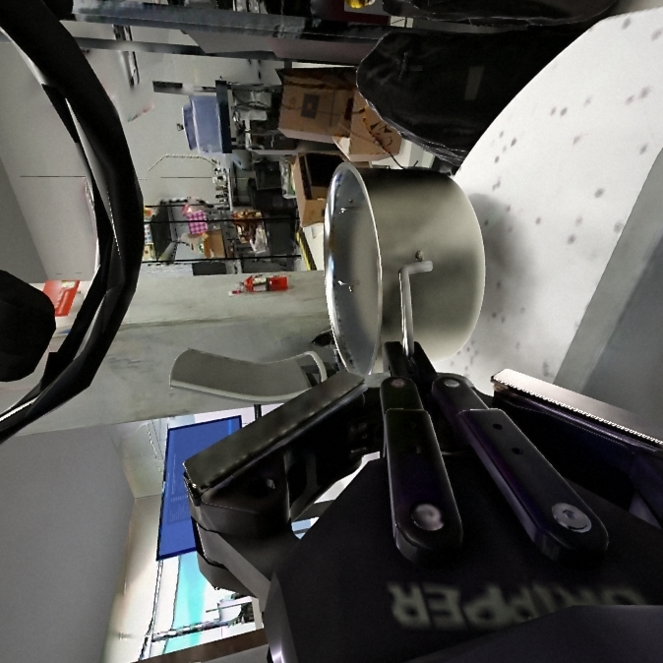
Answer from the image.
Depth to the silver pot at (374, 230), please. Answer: 160 mm
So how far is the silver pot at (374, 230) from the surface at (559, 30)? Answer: 872 mm
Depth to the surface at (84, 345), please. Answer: 73 mm
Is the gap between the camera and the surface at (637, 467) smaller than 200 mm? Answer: Yes
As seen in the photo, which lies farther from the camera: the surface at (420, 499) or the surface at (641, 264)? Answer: The surface at (641, 264)
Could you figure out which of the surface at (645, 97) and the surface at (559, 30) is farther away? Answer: The surface at (559, 30)
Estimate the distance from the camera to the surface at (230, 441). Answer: 89 mm
